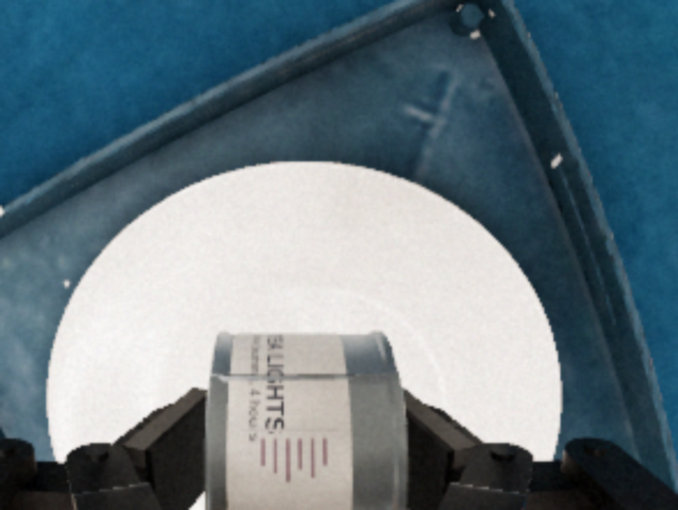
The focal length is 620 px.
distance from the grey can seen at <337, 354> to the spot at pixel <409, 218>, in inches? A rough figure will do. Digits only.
4

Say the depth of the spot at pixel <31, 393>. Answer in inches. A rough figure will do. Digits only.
9

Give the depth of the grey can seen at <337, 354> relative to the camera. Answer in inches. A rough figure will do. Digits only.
5

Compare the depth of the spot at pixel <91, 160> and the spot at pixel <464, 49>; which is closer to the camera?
spot at pixel <91, 160>

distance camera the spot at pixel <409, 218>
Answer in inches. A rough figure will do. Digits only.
9

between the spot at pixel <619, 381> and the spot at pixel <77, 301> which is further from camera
spot at pixel <619, 381>

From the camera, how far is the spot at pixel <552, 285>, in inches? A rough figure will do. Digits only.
10

